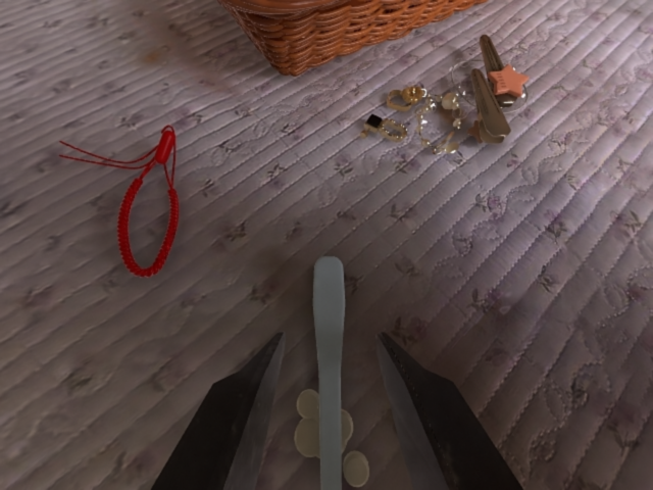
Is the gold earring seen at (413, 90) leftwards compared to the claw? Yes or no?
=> no
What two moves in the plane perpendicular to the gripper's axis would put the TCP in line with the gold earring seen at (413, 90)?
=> right: 6.0 cm and up: 12.8 cm
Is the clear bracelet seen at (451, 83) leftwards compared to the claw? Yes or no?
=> no
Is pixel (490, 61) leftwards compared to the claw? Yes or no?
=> no
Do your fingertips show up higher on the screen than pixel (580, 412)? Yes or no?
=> yes
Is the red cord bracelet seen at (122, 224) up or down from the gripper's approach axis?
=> up
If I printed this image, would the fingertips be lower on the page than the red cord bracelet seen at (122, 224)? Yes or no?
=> yes
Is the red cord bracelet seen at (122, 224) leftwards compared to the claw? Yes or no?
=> yes
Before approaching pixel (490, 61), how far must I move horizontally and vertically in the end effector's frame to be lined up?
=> right: 11.6 cm and up: 14.9 cm
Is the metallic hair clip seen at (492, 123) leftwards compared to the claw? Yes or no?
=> no
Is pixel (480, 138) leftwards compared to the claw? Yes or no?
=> no
